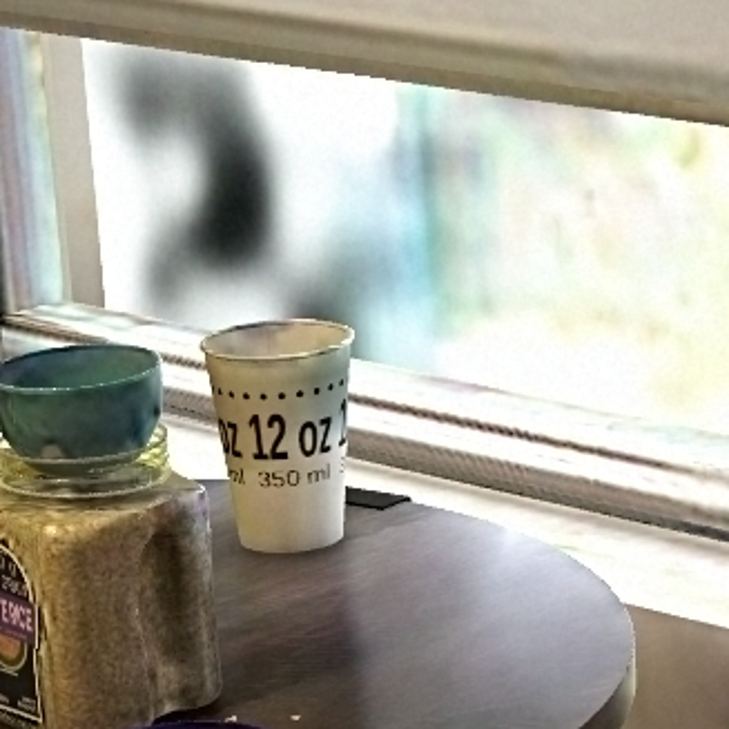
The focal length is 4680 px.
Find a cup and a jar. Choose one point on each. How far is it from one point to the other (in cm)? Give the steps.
Cup: at (282, 364), depth ≈ 270.1 cm
Jar: at (50, 580), depth ≈ 239.8 cm
Difference across the image ≈ 16.0 cm
Depth difference = 270.1 - 239.8 = 30.3 cm
Straight-line distance = √(difference across the image² + depth difference²) = √(16.0² + 30.3²) = 34.3 cm
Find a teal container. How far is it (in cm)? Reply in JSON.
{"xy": [39, 400], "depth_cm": 239.4}
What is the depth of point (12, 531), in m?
2.412
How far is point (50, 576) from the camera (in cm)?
239.7
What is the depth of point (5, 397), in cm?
240.7
